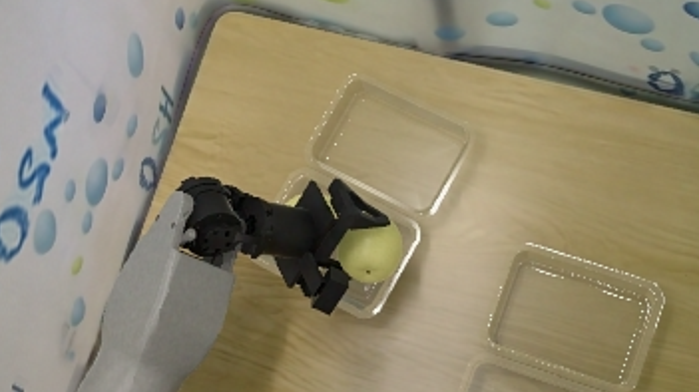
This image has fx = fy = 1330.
Can you measure the clear plastic box at (542,313) to the spot at (178,196)? Tell me briefly.
Answer:
Roughly 1.6 feet in a straight line.
Along the viewing direction, how far away is the clear plastic box at (542,313)? Tell me briefly.
Answer:
Close to 5.1 feet.
Can you tell how far the spot at (582,215) is from the camera? Tell me briefly.
Answer:
About 5.2 feet from the camera.
